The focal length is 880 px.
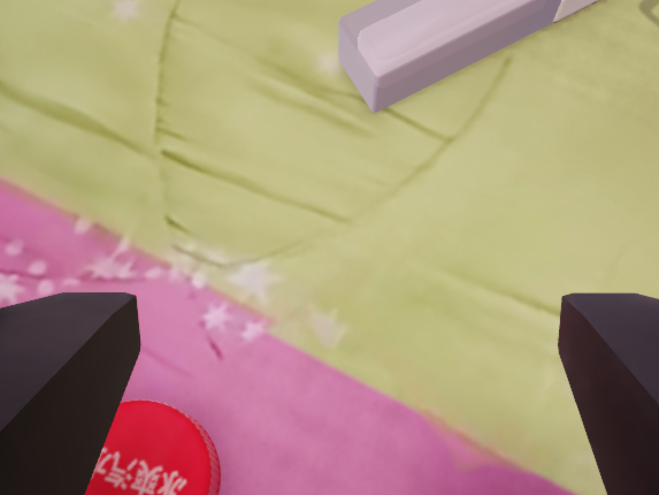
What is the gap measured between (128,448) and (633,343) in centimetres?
11.6

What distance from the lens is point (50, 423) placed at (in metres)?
0.080

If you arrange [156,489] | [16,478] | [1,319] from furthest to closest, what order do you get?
[156,489] > [1,319] > [16,478]

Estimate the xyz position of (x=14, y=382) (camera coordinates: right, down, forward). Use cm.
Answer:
(-2.8, 1.2, 7.9)

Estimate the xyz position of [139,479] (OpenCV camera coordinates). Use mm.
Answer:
(-37, 45, 173)

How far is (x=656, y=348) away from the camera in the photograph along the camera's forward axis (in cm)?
8.6

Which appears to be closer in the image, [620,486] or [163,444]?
[620,486]

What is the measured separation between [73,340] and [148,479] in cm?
9.1

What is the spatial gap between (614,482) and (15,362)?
0.059m

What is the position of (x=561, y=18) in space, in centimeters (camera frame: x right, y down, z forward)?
(5.9, -5.8, 22.0)

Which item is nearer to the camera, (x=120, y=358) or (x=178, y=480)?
(x=120, y=358)

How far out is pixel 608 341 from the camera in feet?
0.290

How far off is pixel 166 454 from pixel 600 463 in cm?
10.6

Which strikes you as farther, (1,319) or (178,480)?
(178,480)

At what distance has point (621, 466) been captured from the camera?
0.272ft

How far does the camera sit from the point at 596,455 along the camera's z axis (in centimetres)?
9.2

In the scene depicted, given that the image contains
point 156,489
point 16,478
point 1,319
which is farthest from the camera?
point 156,489

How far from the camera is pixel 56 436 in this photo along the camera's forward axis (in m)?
0.082

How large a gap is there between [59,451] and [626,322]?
0.195 feet

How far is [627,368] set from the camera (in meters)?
0.081

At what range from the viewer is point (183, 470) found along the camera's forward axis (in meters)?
0.174

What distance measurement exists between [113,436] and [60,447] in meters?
0.097

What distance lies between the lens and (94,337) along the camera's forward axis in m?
0.093
